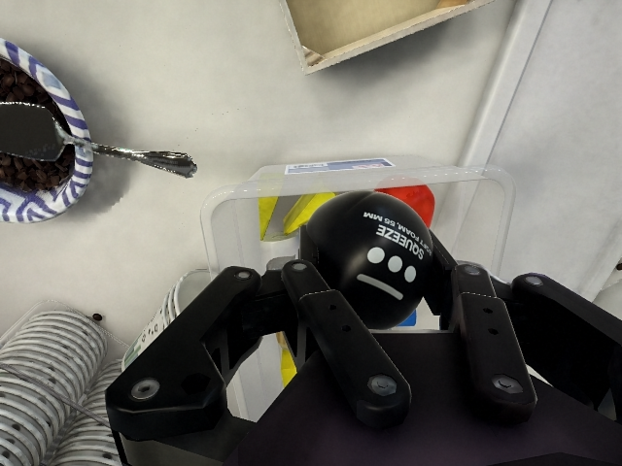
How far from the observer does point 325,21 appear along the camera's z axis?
287 mm

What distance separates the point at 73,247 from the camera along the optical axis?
375 mm

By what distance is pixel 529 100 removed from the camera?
31.7 centimetres

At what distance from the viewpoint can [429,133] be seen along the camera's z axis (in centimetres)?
33.5

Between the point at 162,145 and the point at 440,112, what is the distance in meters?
0.25

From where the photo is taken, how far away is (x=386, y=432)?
7.2 centimetres

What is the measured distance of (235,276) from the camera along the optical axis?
0.12m

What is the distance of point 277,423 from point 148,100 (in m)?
0.31

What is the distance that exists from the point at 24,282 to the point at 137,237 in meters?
0.14

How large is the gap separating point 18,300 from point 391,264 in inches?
17.49

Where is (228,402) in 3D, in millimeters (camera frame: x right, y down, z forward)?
(-108, 224, 488)

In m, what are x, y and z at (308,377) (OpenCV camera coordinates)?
(-0.001, 0.033, 0.085)

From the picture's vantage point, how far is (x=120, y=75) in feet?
1.00

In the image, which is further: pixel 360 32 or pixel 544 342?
pixel 360 32

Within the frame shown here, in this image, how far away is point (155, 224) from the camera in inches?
14.43

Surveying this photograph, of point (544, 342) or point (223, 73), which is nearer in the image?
point (544, 342)

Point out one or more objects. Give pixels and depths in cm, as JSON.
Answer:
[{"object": "yellow toy wedge", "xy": [264, 210], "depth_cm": 33.1}, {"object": "metal cake server", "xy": [17, 126], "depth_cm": 29.2}]

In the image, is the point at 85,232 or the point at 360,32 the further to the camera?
the point at 85,232
